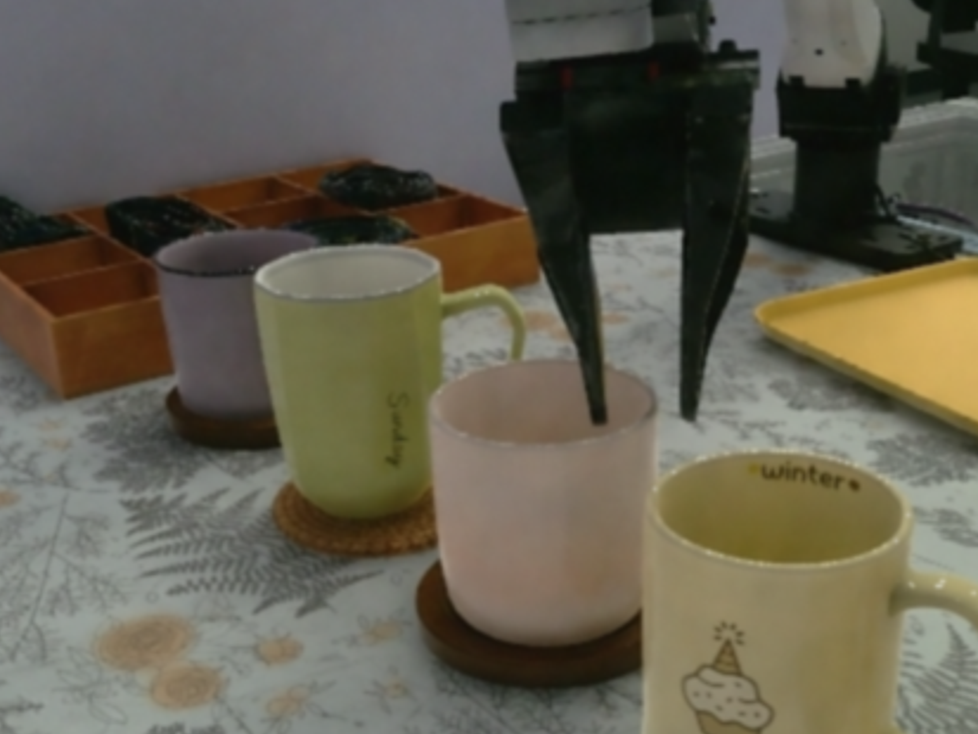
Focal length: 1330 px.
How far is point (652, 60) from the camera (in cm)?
43.2
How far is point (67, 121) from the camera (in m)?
0.988
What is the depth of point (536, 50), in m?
0.382
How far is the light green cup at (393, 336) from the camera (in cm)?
63.9
